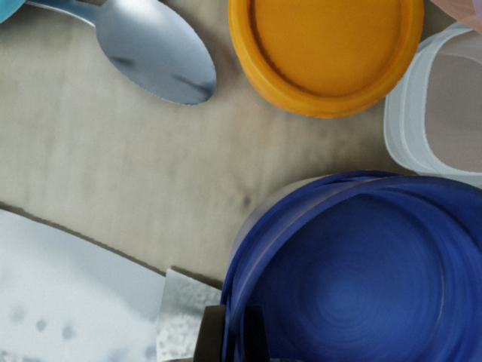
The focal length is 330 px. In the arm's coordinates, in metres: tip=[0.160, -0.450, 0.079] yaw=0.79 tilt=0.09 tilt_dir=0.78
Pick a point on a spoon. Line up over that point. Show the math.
Spoon: at (162, 38)
Going straight down, the gripper lands at: (230, 309)
Gap right in the image ≈ -0.029 m
Gap up in the image ≈ 0.115 m
Image right, in the arm's axes = (cos(yaw), sin(yaw)) = (cos(0.79), sin(0.79)) = (0.704, 0.710)
Image up, in the arm's axes = (-sin(yaw), cos(yaw)) = (-0.710, 0.704)
Move = gap right × image right + gap up × image up = -0.029 × (0.704, 0.710) + 0.115 × (-0.710, 0.704) = (-0.102, 0.060) m
New position = tip + move = (0.160, -0.450) + (-0.102, 0.060) = (0.058, -0.390) m
Distance to move = √((-0.102)² + 0.060²) = 0.118 m
Lined up to begin with (within 0.02 m)? 0.118 ≥ 0.02, so no
